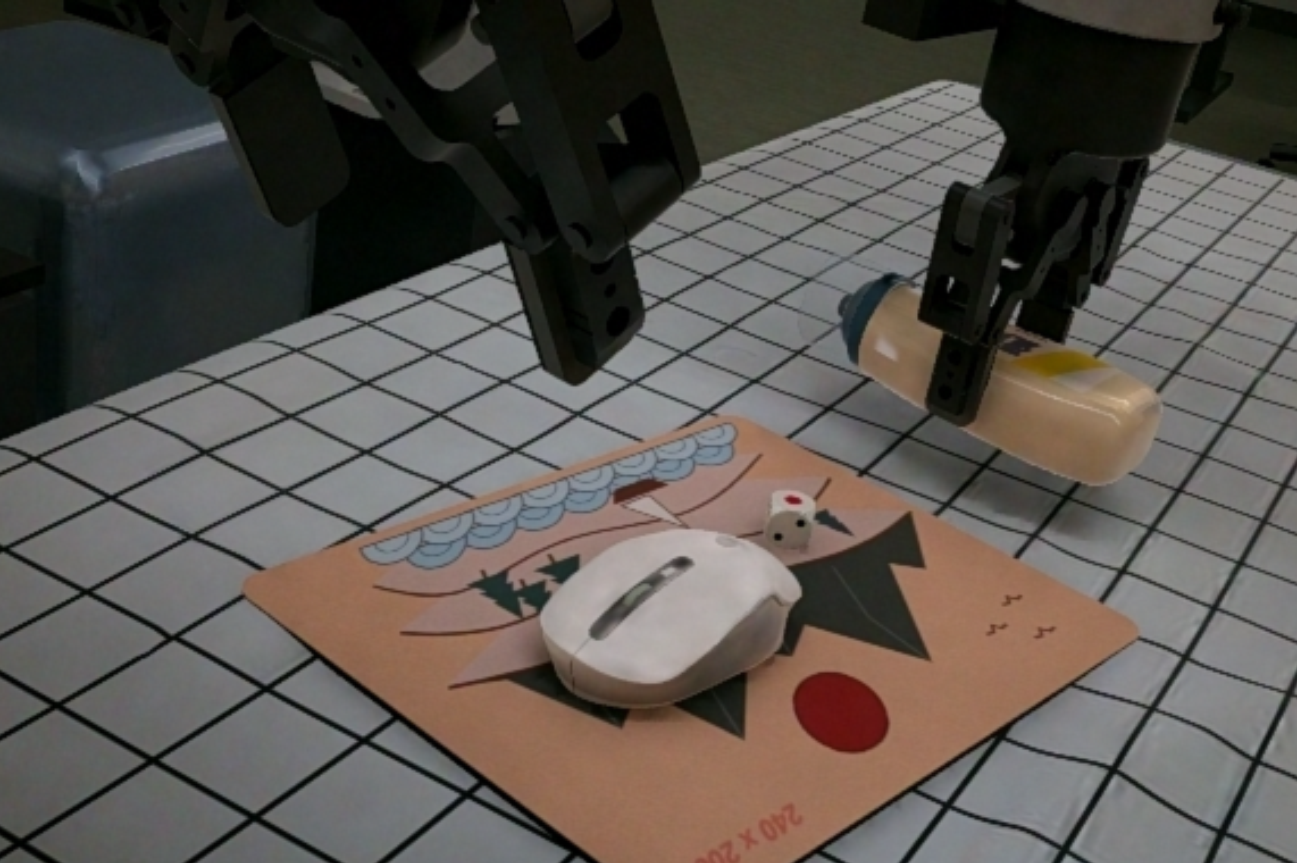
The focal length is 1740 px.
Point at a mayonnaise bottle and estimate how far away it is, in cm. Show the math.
Pixel: (1075, 423)
Opposite edges: (988, 379), (1149, 447)
Size in pixels = sqrt((1149 - 988)^2 + (447 - 379)^2) = 175 px
Real size ≈ 7.5 cm
Distance = focal length * real size / size in pixels = 1740 * 7.5 / 175 = 74.6 cm
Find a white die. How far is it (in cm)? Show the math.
Pixel: (787, 528)
Opposite edges: (784, 546), (794, 490)
Size in pixels = sqrt((794 - 784)^2 + (546 - 490)^2) = 57 px
Real size ≈ 2.2 cm
Distance = focal length * real size / size in pixels = 1740 * 2.2 / 57 = 67.2 cm
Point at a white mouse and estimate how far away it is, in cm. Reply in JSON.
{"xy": [718, 605], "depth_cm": 55.7}
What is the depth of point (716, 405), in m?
0.772
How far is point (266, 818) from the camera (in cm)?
48.1
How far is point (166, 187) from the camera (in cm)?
88.7
